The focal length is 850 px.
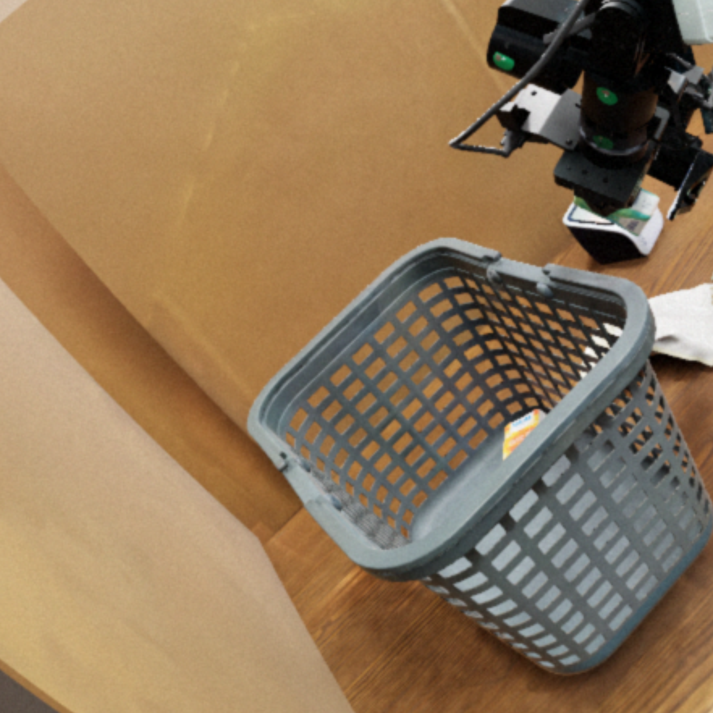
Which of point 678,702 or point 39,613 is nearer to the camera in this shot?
point 39,613

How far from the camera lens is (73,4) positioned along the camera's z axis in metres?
0.994

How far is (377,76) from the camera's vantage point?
1164 mm

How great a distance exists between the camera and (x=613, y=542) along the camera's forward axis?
65.1cm

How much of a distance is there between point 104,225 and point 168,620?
595 millimetres

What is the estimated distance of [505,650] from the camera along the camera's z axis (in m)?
0.818

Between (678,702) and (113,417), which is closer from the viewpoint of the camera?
(678,702)

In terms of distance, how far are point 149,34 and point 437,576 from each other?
2.609 ft

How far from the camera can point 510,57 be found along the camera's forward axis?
58.4cm

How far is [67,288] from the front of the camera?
3.984ft

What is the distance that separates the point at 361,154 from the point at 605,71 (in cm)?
66.4

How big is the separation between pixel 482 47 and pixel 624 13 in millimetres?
770

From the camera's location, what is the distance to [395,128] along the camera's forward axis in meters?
1.193

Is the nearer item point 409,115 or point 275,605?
point 275,605

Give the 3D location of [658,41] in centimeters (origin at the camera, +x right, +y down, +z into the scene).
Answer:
(19.1, -20.4, 49.4)

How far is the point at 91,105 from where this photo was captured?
103.9 centimetres

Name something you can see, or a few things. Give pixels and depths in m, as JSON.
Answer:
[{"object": "gray plastic basket", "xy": [506, 527], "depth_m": 0.597}]

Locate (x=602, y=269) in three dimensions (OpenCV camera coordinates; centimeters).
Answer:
(36.5, -13.0, 122.3)
